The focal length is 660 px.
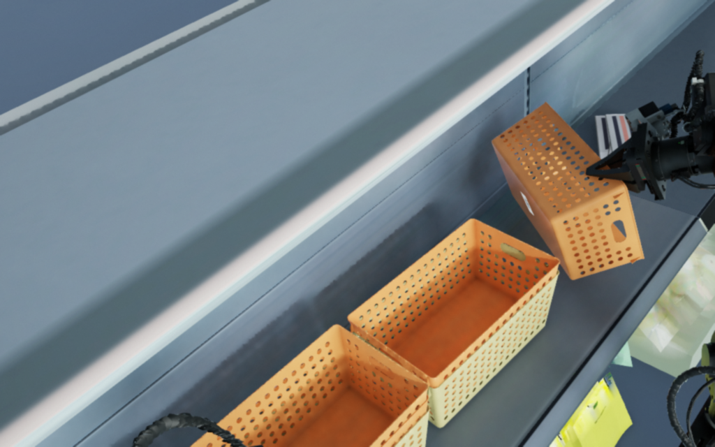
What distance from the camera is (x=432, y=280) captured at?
1037 millimetres

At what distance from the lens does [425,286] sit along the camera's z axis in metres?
1.030

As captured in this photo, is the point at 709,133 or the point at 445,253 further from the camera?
the point at 445,253

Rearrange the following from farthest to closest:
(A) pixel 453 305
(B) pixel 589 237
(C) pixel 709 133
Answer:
(A) pixel 453 305
(B) pixel 589 237
(C) pixel 709 133

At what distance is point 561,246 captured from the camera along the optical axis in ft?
3.293

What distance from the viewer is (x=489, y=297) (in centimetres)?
107.2

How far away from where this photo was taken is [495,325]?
2.909 feet

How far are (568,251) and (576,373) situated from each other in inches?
7.19

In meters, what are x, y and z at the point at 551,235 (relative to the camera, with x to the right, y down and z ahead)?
(0.303, 0.019, 1.029)

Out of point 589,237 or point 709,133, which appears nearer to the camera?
point 709,133

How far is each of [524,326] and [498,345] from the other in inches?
2.46

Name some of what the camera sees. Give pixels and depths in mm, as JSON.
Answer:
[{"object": "orange basket", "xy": [549, 227], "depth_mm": 1001}, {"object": "pale yellow basket", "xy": [438, 394], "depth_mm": 854}]

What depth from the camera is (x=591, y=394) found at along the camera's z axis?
145.2 cm

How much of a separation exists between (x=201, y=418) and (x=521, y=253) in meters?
0.683

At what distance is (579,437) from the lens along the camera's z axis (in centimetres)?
138.8

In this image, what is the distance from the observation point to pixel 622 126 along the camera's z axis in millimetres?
1371

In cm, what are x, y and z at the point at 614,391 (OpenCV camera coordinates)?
(57.5, 37.5, 146.9)

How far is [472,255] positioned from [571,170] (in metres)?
0.207
